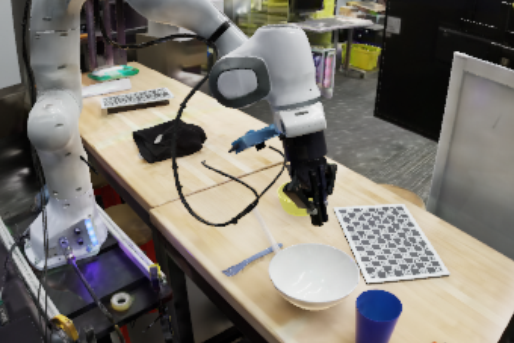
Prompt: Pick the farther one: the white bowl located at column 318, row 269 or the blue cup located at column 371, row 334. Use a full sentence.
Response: Ranking the white bowl located at column 318, row 269 and the blue cup located at column 371, row 334 by depth, the farther comes out as the white bowl.

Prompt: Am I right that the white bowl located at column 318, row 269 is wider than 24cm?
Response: nope

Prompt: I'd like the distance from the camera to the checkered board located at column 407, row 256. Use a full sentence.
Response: The camera sees the checkered board located at column 407, row 256 at a depth of 106.1cm.

